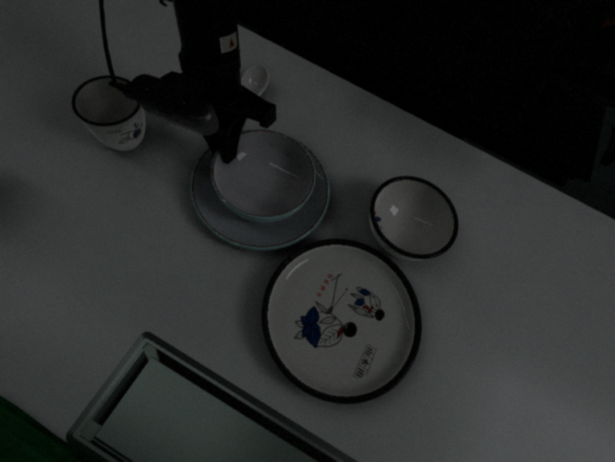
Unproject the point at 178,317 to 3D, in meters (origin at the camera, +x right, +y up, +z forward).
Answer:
(-0.147, -0.098, 0.424)

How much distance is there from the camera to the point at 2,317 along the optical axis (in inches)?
15.67

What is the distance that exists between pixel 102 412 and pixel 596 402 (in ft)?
1.854

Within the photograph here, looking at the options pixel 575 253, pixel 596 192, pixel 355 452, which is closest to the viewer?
pixel 355 452

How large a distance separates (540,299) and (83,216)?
1.965 feet

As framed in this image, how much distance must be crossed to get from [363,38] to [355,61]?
58 millimetres

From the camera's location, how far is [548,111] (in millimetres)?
579

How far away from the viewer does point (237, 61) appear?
380 mm

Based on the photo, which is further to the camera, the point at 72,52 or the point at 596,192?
the point at 596,192

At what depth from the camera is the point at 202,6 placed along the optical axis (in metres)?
0.326

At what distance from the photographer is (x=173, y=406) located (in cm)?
38.5

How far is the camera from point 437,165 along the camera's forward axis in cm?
56.7

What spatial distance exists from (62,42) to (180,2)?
1.163 feet

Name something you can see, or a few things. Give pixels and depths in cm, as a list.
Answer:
- white plate (326, 322): 43.5 cm
- white bowl (415, 228): 50.6 cm
- light blue bowl (278, 178): 50.3 cm

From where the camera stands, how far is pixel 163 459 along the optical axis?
36.5cm

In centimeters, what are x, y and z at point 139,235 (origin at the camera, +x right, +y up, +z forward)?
(-20.6, -0.5, 45.6)

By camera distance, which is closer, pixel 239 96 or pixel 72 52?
pixel 239 96

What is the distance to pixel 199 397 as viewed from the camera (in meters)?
0.391
